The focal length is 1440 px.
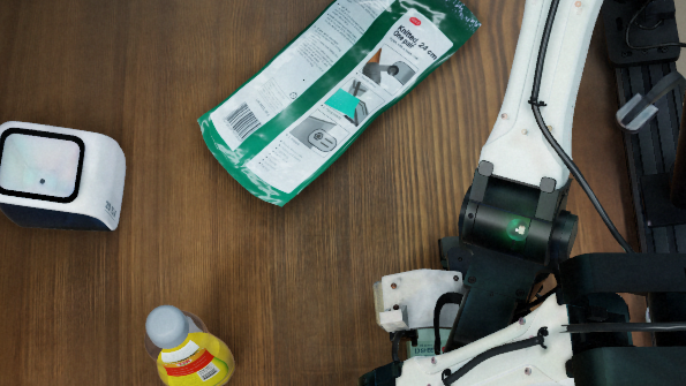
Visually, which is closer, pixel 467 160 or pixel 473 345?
pixel 473 345

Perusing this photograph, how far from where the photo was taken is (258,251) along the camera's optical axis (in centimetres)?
141.7

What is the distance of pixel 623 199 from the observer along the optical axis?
138.9 centimetres

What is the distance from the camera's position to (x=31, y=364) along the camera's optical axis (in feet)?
4.592

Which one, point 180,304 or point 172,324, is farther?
point 180,304

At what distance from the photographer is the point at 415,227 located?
4.612 feet

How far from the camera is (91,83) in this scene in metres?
1.521

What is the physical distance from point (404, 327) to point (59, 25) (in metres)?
0.572

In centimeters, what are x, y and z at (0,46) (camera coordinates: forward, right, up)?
(155.5, -37.1, 15.9)

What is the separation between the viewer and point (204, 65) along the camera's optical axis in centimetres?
151.2

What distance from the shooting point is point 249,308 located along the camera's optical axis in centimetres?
139.4

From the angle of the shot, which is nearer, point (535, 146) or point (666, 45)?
point (535, 146)

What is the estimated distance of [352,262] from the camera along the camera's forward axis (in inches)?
55.10

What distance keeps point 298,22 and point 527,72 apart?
0.506 m

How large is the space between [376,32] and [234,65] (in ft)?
0.503

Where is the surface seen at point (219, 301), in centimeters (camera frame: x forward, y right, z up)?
(140.1, -12.0, -10.6)

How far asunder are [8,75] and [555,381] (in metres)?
0.842

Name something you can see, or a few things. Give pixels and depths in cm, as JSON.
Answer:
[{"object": "white barcode scanner", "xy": [22, 160], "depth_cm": 143.1}, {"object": "green white package", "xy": [321, 84], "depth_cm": 147.2}, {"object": "clear bottle", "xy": [186, 372], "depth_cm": 129.1}]
